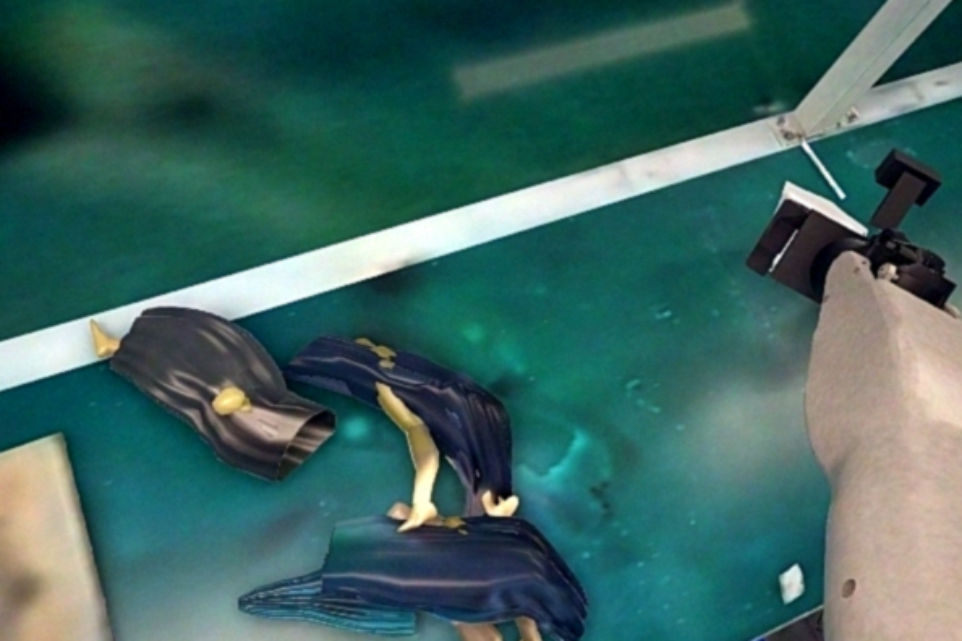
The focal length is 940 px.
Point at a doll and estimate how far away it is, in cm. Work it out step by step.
Position in the image: (217, 376)
Endpoints: (139, 316), (307, 457)
Size in the image = √((307 − 139)² + (457 − 316)²) = 219 px
Real size ≈ 17.1 cm
Depth = focal length × real size / size in the image = 940 × 17.1 / 219 = 73.4 cm
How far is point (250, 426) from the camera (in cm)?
69.4
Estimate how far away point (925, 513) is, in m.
0.481
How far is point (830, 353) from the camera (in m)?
0.621
